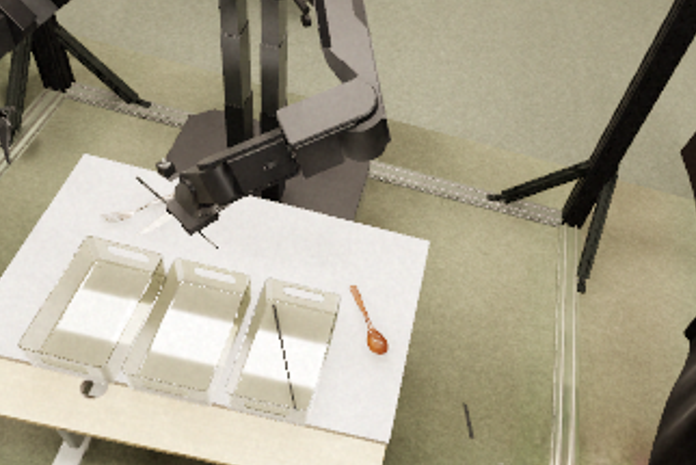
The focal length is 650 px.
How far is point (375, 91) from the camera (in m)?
1.060
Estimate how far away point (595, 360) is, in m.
2.183
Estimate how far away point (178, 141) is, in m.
2.023
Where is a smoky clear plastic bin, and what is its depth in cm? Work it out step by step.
Location: (303, 325)
Endpoints: (263, 417), (300, 285)
Apparent size = sqrt((300 - 263)**2 + (417 - 285)**2) = 137 px
Physical size ~ 27.0 cm
Depth = focal length * physical size / apparent size = 650 * 27.0 / 137 = 128.1 cm
